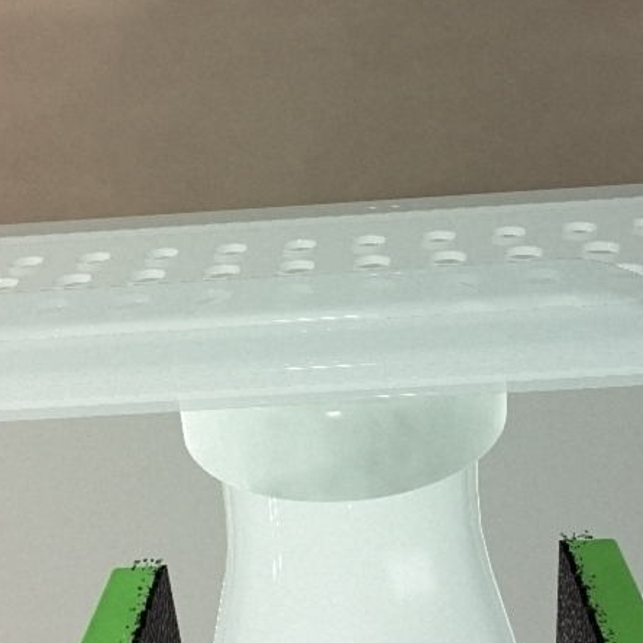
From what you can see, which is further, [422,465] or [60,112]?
[60,112]

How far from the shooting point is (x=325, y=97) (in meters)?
0.152

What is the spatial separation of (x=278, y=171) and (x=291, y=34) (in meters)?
0.025

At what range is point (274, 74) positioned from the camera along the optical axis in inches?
5.93

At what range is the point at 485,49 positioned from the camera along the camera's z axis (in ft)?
0.483

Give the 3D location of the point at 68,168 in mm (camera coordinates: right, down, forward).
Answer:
(-46, -28, 161)

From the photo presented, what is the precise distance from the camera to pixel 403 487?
0.122m

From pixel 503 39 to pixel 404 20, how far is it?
0.017 meters

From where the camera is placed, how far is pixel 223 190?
162 millimetres

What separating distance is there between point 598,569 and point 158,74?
0.110m

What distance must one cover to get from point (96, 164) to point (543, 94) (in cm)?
8.1

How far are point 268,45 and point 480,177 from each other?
4.5 cm

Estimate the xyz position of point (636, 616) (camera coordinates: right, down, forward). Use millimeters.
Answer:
(45, 42, 120)

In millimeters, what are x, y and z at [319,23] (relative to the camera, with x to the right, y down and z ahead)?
(0, -50, 146)

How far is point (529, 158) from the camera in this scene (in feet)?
0.515

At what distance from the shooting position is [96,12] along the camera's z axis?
146mm

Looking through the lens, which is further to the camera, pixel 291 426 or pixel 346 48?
pixel 346 48

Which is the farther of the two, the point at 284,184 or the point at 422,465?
the point at 284,184

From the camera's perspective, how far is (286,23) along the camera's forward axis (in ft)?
0.480

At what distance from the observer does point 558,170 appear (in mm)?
158

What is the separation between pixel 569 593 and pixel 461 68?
8.9 centimetres
